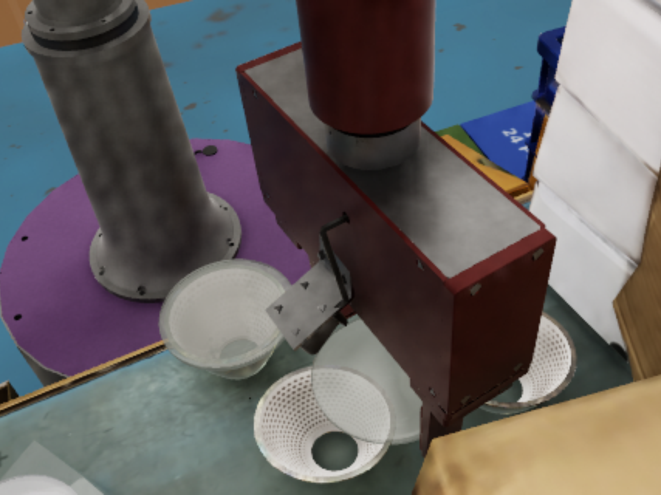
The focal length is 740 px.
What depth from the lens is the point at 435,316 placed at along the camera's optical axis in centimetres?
25.7

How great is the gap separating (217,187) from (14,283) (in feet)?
1.22

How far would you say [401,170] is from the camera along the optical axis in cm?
27.7

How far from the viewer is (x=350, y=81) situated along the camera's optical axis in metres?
0.24

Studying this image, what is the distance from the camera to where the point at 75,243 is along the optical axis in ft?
4.18

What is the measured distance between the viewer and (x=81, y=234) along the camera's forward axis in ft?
4.22

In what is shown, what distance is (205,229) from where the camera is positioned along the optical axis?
46.34 inches

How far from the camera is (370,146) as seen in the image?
270 mm

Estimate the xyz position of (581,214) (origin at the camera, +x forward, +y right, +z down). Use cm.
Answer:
(45.1, 15.4, -2.0)

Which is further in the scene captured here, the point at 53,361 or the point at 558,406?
the point at 53,361

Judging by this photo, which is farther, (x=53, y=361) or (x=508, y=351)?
(x=53, y=361)

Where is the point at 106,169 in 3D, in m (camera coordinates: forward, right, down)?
(1.025, -0.308, -0.107)

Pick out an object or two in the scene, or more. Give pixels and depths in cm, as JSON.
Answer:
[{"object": "translucent plastic lid", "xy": [231, 328], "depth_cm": 44.7}, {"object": "truncated cone", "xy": [299, 427], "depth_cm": 43.8}]

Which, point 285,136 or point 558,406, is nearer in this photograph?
point 558,406

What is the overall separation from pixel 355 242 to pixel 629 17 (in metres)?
0.18

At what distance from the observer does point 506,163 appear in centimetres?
154.0

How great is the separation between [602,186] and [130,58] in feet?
2.24

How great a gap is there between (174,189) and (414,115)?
864 mm
